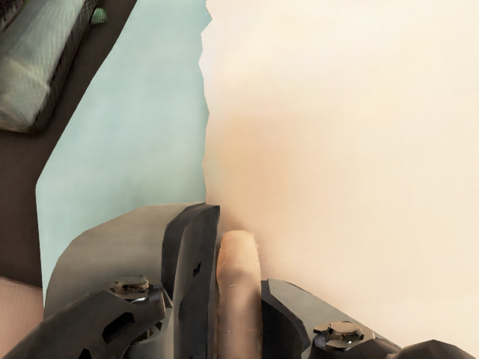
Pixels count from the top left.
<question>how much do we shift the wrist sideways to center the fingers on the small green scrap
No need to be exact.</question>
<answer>Left: 6 centimeters</answer>
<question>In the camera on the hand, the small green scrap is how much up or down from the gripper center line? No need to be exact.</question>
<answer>Up: 8 centimeters</answer>
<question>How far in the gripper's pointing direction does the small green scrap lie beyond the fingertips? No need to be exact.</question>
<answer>13 centimeters</answer>
